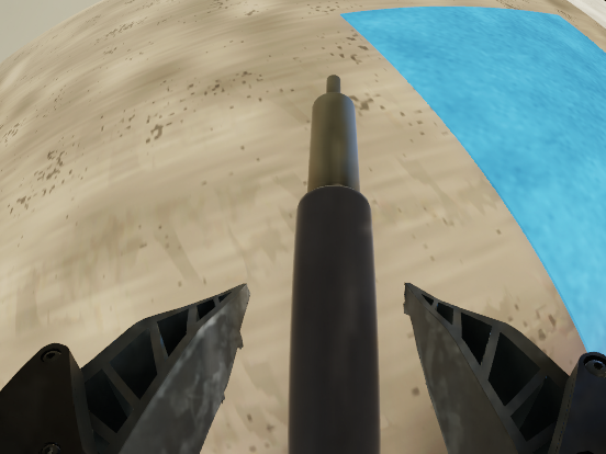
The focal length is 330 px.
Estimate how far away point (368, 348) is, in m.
0.097
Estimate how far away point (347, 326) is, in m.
0.097
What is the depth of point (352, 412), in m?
0.086
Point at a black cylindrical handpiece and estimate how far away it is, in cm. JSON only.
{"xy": [343, 445], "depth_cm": 8.1}
